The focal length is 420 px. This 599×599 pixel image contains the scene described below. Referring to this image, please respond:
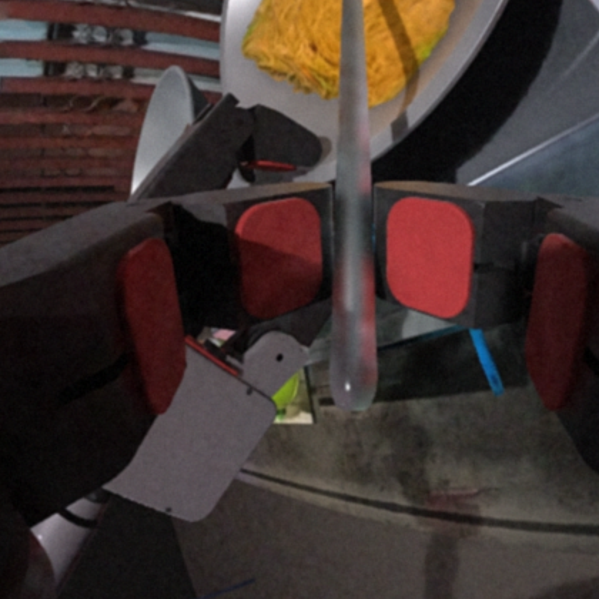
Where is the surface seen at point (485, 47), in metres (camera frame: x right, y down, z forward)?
(0.131, -0.185, 0.250)

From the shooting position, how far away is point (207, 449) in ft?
0.900

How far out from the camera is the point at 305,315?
0.299 meters

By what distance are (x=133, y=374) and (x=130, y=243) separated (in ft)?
0.081

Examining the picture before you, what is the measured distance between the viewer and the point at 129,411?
73 mm

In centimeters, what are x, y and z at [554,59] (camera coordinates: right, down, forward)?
(16.0, -15.7, 20.8)

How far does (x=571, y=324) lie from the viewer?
0.214 feet

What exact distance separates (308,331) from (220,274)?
188 millimetres

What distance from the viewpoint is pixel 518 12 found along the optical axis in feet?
0.726

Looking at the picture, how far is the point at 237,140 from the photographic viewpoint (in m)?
0.245

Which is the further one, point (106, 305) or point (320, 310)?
point (320, 310)

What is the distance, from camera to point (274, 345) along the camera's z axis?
29.0 cm

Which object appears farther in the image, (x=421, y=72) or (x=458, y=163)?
(x=458, y=163)

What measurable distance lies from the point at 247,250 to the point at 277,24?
1.098 feet

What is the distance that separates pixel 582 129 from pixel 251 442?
30.6 cm

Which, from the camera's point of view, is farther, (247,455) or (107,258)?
(247,455)

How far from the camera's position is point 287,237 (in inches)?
4.87
